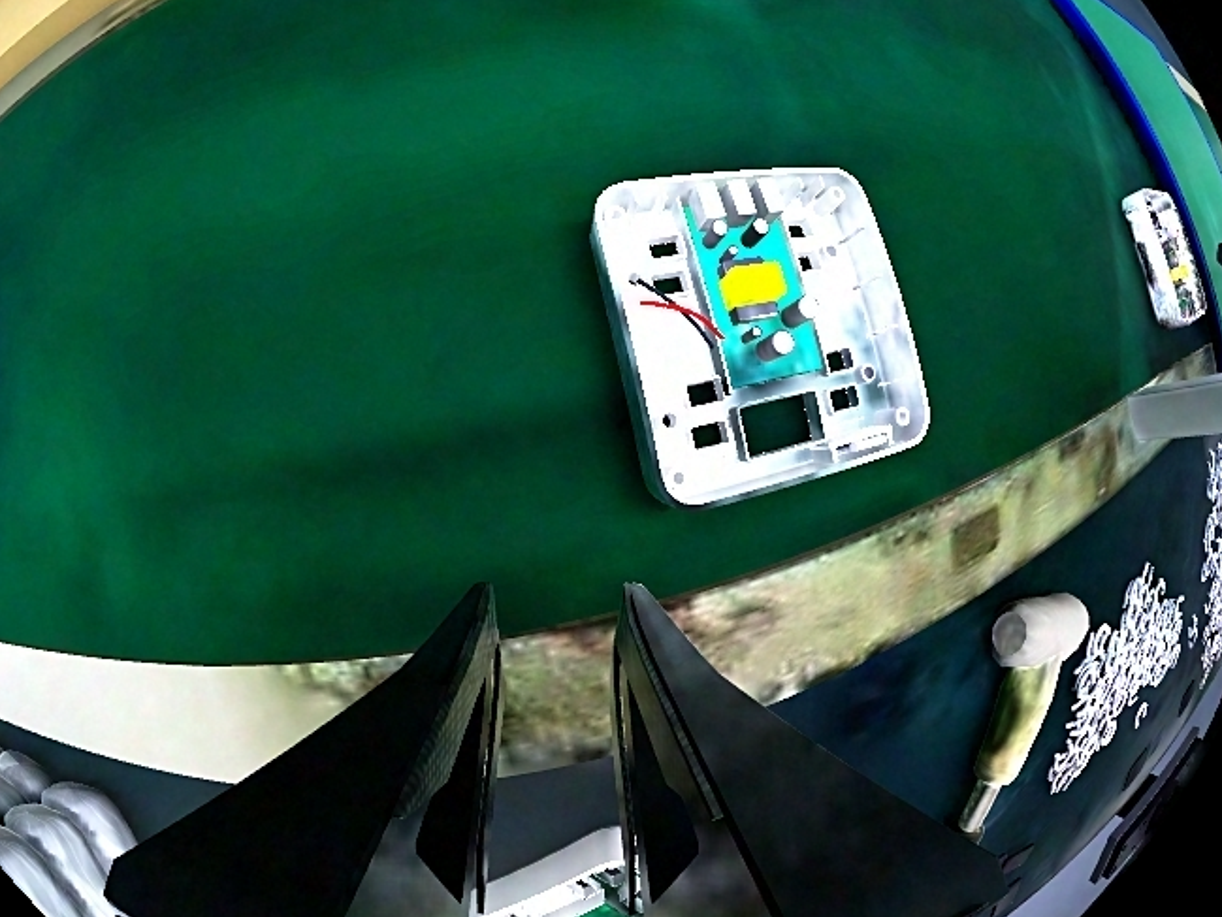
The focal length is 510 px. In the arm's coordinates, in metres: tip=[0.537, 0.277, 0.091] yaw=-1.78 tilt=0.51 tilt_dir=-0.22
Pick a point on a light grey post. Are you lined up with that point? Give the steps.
Light grey post: at (1138, 417)
Where the gripper would land: (552, 554)
Offset right in the image: about 0.335 m
Offset up in the image: about 0.039 m
Image right, in the arm's axes = (cos(yaw), sin(yaw)) = (cos(-1.78), sin(-1.78)) = (-0.208, -0.978)
Image up, in the arm's axes = (-sin(yaw), cos(yaw)) = (0.978, -0.208)
Move = offset right * image right + offset up * image up = 0.335 * (-0.208, -0.978) + 0.039 * (0.978, -0.208) = (-0.032, -0.336) m
Goal = tip + move = (0.537, 0.277) + (-0.032, -0.336) = (0.505, -0.059) m
Distance to move = sqrt((-0.032)^2 + (-0.336)^2) = 0.338 m
Lined up (within 0.02 m)? 0.338 >= 0.02, so no
